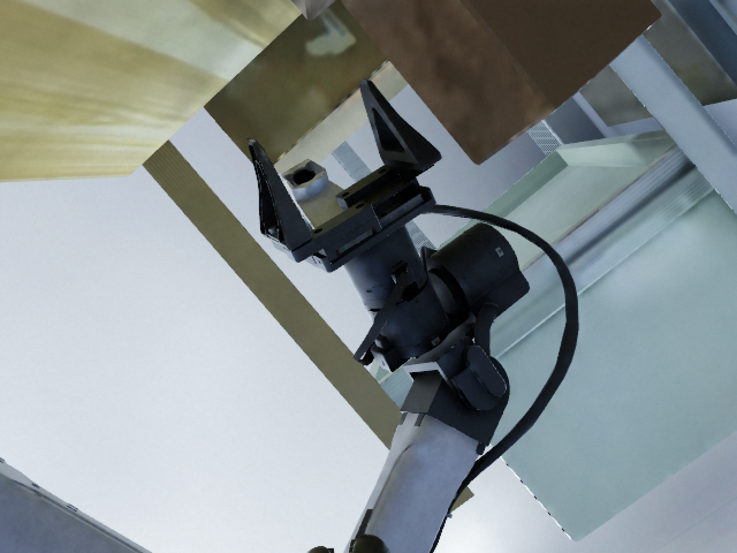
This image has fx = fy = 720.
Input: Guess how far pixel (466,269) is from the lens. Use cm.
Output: 57.8 cm
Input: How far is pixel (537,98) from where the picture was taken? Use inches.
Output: 15.9 in
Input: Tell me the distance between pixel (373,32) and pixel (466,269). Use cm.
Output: 19.7 cm
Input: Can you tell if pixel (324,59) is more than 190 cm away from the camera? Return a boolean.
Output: False
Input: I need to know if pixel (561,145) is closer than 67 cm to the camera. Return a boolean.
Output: False
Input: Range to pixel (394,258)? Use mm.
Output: 539 mm
